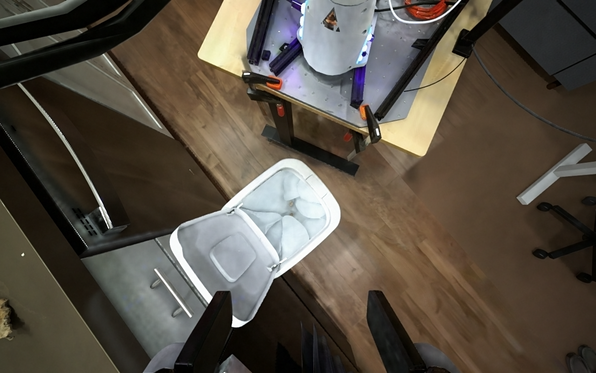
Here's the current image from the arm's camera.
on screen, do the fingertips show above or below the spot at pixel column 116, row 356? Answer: In the image, the fingertips are above the spot at pixel column 116, row 356.
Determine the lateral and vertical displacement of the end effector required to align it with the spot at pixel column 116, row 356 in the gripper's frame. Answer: Roughly 10.5 inches to the left and 8.1 inches down.
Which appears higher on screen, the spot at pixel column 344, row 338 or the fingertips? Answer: In the picture, the fingertips appear higher than the spot at pixel column 344, row 338.
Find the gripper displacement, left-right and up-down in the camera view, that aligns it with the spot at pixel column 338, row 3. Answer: Shift it 2.6 inches to the right and 13.0 inches up.
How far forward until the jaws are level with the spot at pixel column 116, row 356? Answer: 4.3 inches in the pointing direction.
